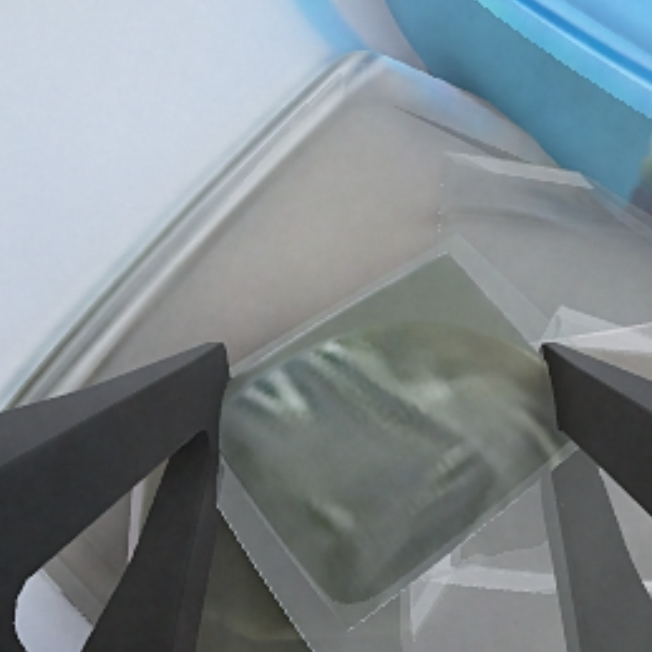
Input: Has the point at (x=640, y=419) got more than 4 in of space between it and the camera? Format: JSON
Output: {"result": false}
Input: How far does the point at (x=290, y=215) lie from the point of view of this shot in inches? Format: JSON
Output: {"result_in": 6}
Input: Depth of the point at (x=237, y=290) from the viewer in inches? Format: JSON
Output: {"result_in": 5}
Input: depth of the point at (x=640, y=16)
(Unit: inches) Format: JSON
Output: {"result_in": 5}
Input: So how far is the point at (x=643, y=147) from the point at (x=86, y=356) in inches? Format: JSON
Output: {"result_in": 5}
